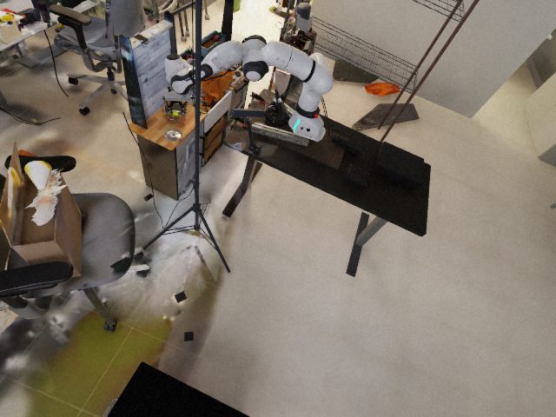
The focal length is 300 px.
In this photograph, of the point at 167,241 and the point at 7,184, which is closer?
the point at 7,184

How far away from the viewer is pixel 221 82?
2127 mm

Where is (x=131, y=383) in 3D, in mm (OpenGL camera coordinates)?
(-557, -666, -1156)

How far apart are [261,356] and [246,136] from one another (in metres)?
1.267

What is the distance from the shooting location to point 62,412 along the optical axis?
1.424 m

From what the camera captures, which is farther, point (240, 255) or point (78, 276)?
point (240, 255)

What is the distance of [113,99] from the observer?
2619mm

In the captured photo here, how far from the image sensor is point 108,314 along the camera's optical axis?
5.264ft

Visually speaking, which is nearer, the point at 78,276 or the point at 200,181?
the point at 78,276

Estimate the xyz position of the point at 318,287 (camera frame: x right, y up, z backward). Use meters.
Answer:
(0.277, -0.545, -2.083)

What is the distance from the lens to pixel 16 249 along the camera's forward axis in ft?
3.321

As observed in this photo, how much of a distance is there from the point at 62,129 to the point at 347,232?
2.340 m

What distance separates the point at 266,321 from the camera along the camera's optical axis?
6.150 feet

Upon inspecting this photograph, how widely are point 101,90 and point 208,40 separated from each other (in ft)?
3.333

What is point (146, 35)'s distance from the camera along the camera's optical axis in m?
1.469

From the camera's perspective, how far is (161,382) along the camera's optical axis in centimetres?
117.9

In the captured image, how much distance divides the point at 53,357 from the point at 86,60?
1868 millimetres
